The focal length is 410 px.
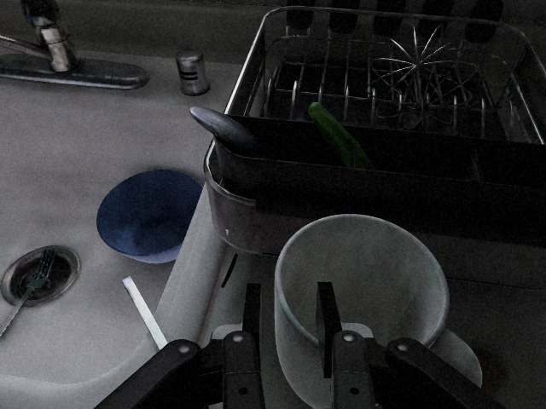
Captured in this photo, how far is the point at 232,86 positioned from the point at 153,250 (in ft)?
0.923

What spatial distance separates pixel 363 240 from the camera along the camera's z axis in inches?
10.59

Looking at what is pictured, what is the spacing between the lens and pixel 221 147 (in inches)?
11.29

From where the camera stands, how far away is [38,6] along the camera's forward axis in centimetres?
53.8

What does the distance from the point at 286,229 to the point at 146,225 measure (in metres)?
0.413

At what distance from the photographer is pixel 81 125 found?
62.2 cm

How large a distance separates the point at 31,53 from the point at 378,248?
55.5cm

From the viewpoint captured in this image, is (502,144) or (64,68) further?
(64,68)

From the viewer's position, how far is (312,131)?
309 millimetres

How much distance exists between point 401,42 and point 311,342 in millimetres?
558

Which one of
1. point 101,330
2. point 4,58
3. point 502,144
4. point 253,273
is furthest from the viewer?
point 4,58

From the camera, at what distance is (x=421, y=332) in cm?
24.4

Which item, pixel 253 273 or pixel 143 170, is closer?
pixel 253 273

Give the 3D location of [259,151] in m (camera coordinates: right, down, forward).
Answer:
(-0.010, -0.040, 0.307)

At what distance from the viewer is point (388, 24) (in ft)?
1.819

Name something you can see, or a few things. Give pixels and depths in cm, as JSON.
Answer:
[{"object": "fork", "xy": [37, 282], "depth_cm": 62.8}, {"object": "steel spoon", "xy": [203, 115], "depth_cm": 29.2}, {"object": "silver faucet", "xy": [57, 36], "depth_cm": 57.2}, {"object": "metal air gap cap", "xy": [190, 78], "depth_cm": 57.7}, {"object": "metal whisk", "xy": [417, 113], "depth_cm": 39.3}]

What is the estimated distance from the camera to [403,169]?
0.320 m

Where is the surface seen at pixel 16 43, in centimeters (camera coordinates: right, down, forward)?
(-34.2, -21.6, 54.1)
